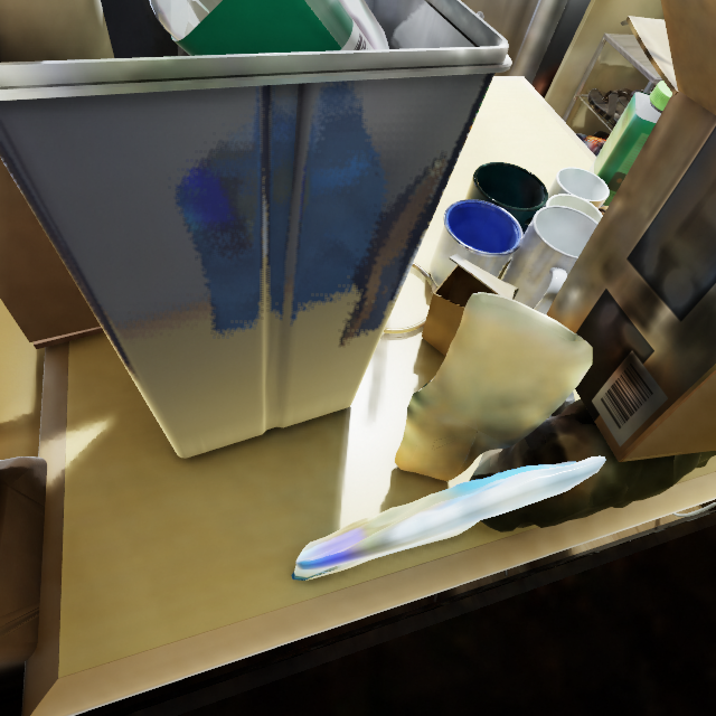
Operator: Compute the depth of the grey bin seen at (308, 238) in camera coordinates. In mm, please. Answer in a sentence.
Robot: Measured from the camera, the grey bin seen at (308, 238) is 262 millimetres away.
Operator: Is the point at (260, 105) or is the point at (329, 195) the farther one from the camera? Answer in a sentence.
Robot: Of the pair the point at (260, 105) and the point at (329, 195), the one farther out is the point at (329, 195).
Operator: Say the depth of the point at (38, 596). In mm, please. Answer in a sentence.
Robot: In this image, the depth of the point at (38, 596) is roughly 367 millimetres.
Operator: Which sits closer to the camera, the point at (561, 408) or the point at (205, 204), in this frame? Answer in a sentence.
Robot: Of the point at (561, 408) and the point at (205, 204), the one in front from the camera's view is the point at (205, 204).
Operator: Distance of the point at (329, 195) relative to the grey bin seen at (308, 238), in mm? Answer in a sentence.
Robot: The distance separating the grey bin seen at (308, 238) and the point at (329, 195) is roughly 30 millimetres.
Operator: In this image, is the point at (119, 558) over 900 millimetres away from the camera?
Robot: No
